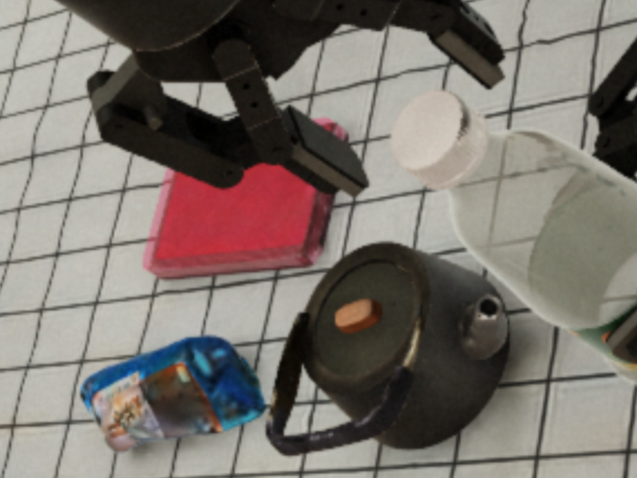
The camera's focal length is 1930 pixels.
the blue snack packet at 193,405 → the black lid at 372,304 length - 0.151 m.
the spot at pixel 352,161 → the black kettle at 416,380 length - 0.233 m.
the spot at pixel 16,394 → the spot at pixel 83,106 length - 0.199 m.
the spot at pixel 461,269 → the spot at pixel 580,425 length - 0.103 m.
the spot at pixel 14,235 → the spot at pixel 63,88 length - 0.106 m.
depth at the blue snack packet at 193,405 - 1.019 m.
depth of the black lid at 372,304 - 0.913 m.
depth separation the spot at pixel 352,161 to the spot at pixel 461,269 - 0.251 m.
